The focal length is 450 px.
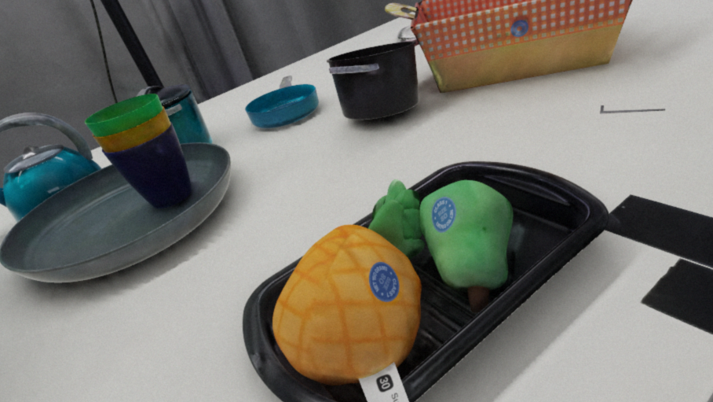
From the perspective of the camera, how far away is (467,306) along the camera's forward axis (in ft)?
0.935

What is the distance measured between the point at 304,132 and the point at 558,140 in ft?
1.117

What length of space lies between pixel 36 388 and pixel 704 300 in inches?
17.80

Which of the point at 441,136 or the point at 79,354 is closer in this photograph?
the point at 79,354

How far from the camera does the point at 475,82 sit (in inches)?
23.95

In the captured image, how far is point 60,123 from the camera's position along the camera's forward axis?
23.68 inches

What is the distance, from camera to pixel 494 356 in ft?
0.840

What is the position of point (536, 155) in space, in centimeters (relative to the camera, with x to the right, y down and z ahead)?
(17.4, -4.4, 42.8)

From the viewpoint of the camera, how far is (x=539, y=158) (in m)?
0.422

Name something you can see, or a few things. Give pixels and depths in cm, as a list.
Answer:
- green toy pear (474, 209): 29.1 cm
- purple cup (155, 169): 49.6 cm
- plush pineapple (361, 299): 23.2 cm
- red checkered box (572, 17): 53.0 cm
- grey plate (83, 243): 50.9 cm
- teal kettle (34, 181): 57.0 cm

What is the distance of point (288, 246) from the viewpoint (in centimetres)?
40.8

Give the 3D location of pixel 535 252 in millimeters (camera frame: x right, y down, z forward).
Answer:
(127, 36, 312)

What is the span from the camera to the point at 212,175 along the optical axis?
574 millimetres

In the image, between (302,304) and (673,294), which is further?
(673,294)

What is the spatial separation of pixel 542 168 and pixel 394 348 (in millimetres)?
256

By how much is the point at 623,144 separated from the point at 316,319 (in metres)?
0.338

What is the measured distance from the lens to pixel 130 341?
0.354 metres

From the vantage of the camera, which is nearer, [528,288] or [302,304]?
[302,304]
